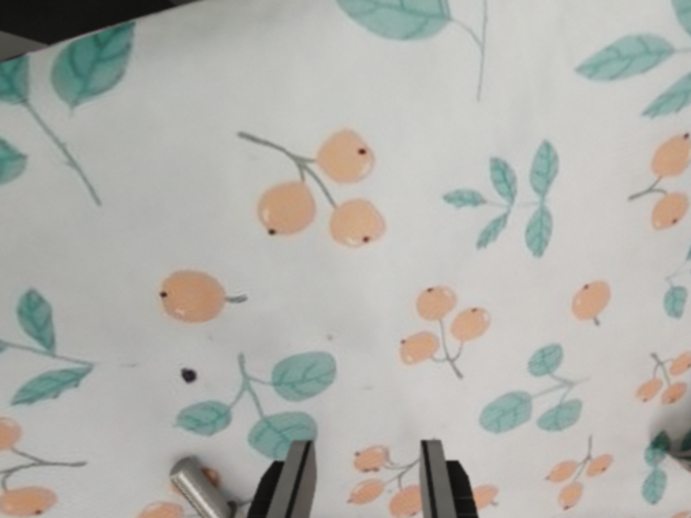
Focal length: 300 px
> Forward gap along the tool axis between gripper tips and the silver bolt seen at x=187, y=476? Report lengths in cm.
~2.9 cm
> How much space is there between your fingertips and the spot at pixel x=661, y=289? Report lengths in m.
~0.186 m
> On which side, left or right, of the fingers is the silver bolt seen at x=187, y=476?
Left
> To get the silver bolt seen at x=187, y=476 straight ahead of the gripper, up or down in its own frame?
Down
